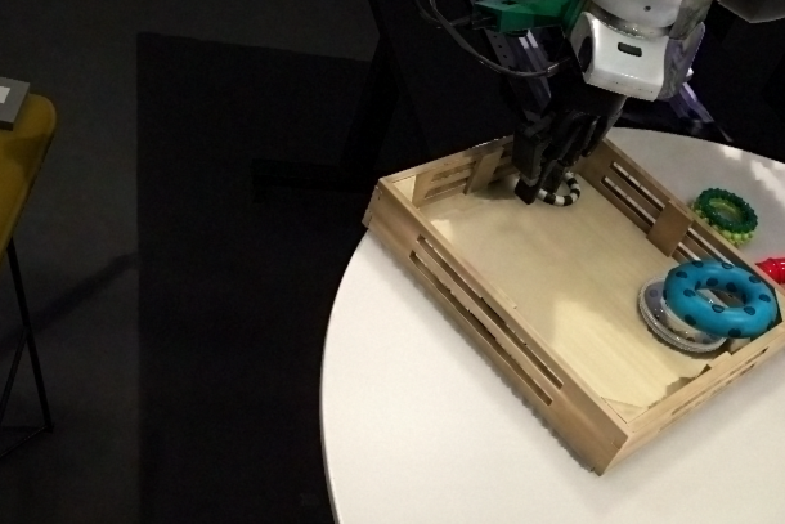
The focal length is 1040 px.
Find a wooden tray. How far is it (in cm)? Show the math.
Location: (564, 331)
Edge pixels: (474, 146), (710, 400)
Apparent size = sqrt((710 - 474)^2 + (400 - 146)^2) = 347 px
Physical size ≈ 30.4 cm
Depth = focal length * physical size / apparent size = 1040 * 30.4 / 347 = 91.1 cm
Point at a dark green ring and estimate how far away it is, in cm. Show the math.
Location: (738, 201)
Edge pixels: (701, 193), (754, 229)
Apparent size = sqrt((754 - 701)^2 + (229 - 193)^2) = 64 px
Physical size ≈ 6.3 cm
Depth = focal length * physical size / apparent size = 1040 * 6.3 / 64 = 102.4 cm
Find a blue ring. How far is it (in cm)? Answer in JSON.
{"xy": [714, 316], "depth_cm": 88.5}
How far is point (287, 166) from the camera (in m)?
2.555
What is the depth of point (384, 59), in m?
2.347
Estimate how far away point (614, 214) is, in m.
1.053
